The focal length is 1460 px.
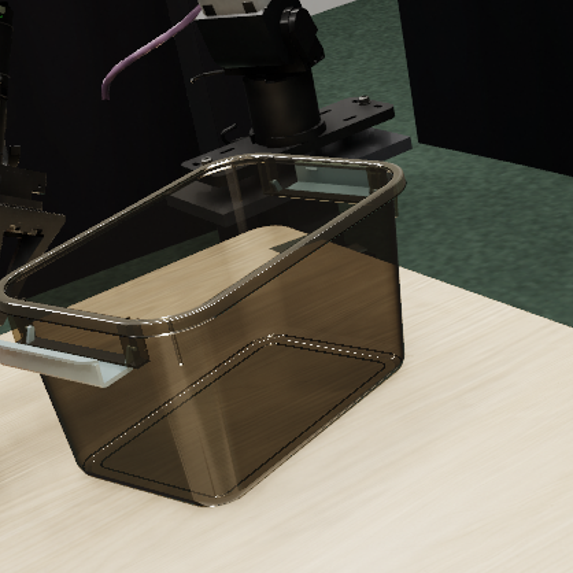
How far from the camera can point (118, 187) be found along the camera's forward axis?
9.247ft

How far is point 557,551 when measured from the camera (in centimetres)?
72.1

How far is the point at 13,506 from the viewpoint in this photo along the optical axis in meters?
0.866

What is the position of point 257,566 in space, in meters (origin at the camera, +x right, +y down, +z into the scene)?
(-0.015, 0.147, 0.759)

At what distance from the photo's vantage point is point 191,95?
2.579 metres

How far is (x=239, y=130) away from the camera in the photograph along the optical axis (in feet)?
8.437

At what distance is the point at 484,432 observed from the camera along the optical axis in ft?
2.761

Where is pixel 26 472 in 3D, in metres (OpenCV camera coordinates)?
(-0.162, 0.116, 0.903)

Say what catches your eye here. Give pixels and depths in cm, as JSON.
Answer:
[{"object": "translucent storage box", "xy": [247, 354], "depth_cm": 79.9}]

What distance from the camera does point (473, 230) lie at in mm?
2684

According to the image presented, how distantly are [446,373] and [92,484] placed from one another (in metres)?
0.231

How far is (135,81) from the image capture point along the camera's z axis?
2.784 m
